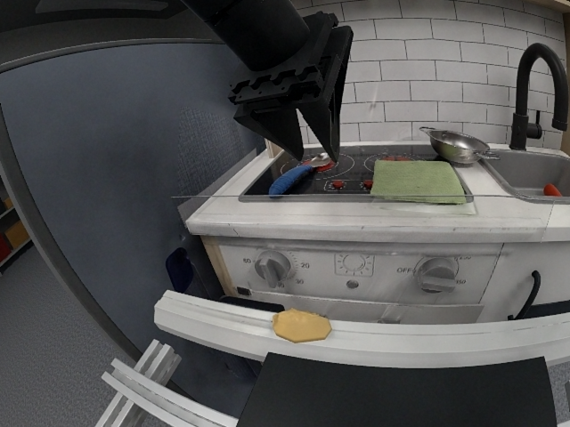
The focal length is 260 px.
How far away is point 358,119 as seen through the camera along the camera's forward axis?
0.43 m

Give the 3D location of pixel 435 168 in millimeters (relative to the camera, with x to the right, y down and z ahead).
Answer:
(191, -57, 283)

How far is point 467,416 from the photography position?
69 millimetres

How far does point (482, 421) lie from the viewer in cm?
6.4

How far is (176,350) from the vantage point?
366 millimetres

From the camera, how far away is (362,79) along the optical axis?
390 millimetres

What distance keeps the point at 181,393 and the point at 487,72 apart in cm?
78.2

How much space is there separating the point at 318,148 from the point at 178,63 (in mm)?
288

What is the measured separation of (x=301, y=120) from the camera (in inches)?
18.32

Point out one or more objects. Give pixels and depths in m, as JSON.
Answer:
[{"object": "silver metal cookware", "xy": [463, 144], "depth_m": 0.329}, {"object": "oven knob", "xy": [266, 269], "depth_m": 0.272}, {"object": "spoon", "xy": [318, 160], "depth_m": 0.373}]

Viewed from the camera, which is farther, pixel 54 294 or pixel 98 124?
pixel 54 294

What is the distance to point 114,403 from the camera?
117 millimetres

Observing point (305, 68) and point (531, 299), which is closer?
point (305, 68)

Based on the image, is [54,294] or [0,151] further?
[54,294]

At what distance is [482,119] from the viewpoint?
0.35 m

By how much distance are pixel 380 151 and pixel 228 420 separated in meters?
0.39

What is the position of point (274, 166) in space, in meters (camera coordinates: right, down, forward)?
(-0.016, -0.072, 0.391)

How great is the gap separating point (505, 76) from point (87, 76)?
633 millimetres
